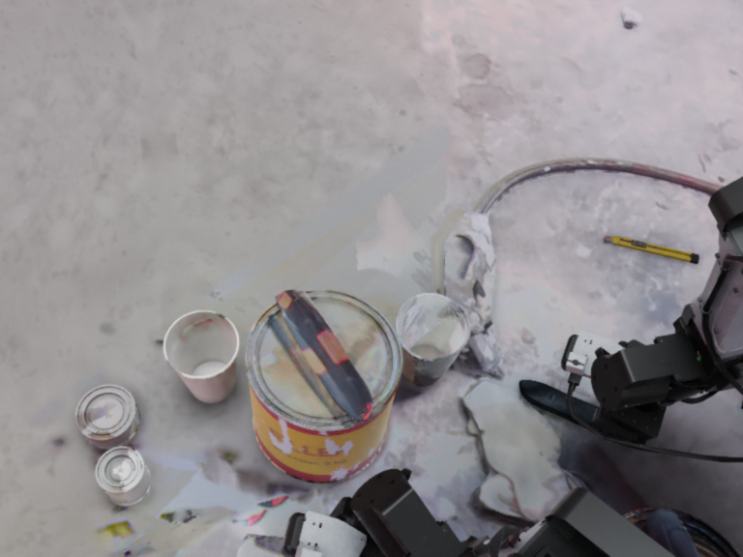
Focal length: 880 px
> Would you mind estimating how wide the cup at (199,355) is (mm)?
86
> distance from camera to the off-white slab at (511,461) (mm)?
1073
> Depth-wise, which is further back, the large yellow can at (292,460) or the hose?
hose
